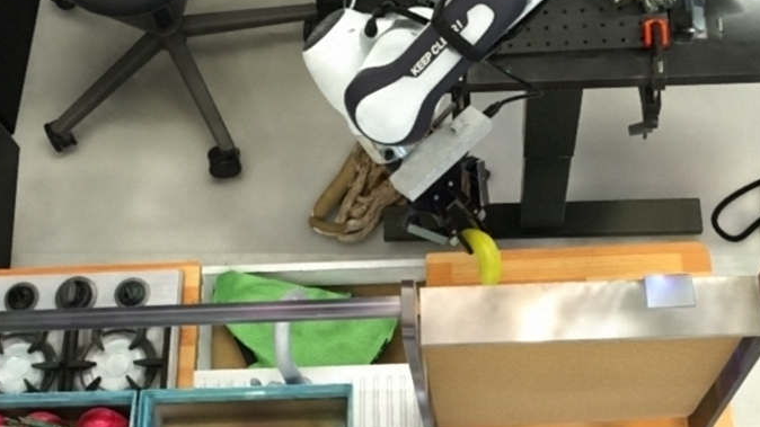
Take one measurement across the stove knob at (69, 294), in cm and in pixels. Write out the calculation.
Physical size ≈ 4.5 cm
Opposite edges: (58, 294), (91, 294)
Size in the image = 91 − 58 = 33 px
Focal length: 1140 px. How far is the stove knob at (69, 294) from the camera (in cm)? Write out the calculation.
Depth = focal length × physical size ÷ size in the image = 1140 × 4.5 ÷ 33 = 155.5 cm
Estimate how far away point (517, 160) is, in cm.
229.5
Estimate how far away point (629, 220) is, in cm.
219.0
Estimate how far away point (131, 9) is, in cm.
203.7
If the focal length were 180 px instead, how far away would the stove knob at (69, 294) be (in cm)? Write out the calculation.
Depth = focal length × physical size ÷ size in the image = 180 × 4.5 ÷ 33 = 24.5 cm
